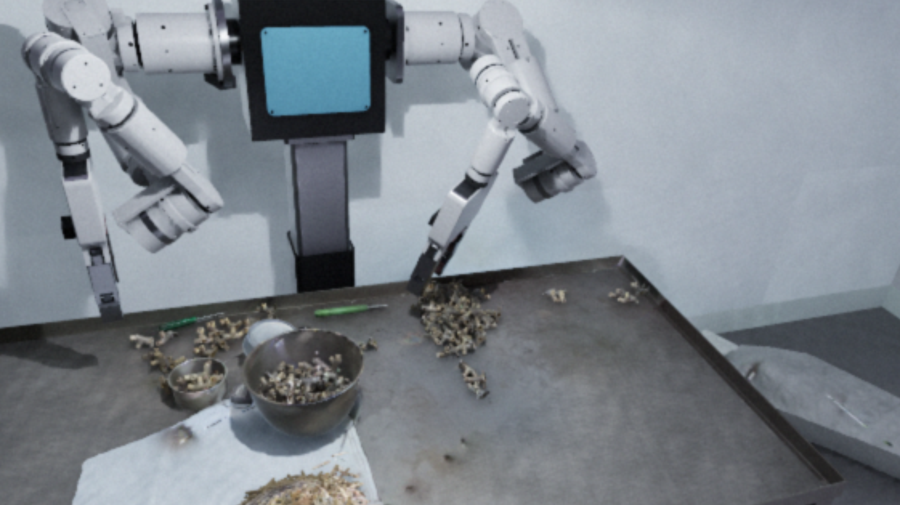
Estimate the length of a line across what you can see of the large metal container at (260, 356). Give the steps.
Real span ≈ 19.9 cm
Opposite edges: (255, 406), (363, 352)
Span in the image = √((363 − 255)² + (406 − 352)²) = 121 px
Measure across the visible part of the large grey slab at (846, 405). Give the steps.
Real span ≈ 24.4 cm
Opposite edges: (826, 447), (860, 378)
Span in the image = √((860 − 826)² + (447 − 378)²) = 77 px
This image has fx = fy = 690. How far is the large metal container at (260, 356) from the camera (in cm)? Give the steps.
Distance from the camera = focal length × real span / span in the image = 690 × 19.9 / 121 = 113.5 cm
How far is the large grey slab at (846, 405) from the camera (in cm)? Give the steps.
Distance from the camera = focal length × real span / span in the image = 690 × 24.4 / 77 = 218.6 cm
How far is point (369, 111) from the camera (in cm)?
147.8
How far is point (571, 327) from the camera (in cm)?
151.8
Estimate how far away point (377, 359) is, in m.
1.38
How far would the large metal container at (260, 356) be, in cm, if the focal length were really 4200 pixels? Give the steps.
Distance from the camera = focal length × real span / span in the image = 4200 × 19.9 / 121 = 690.7 cm
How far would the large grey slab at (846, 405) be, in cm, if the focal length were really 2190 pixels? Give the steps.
Distance from the camera = focal length × real span / span in the image = 2190 × 24.4 / 77 = 694.0 cm
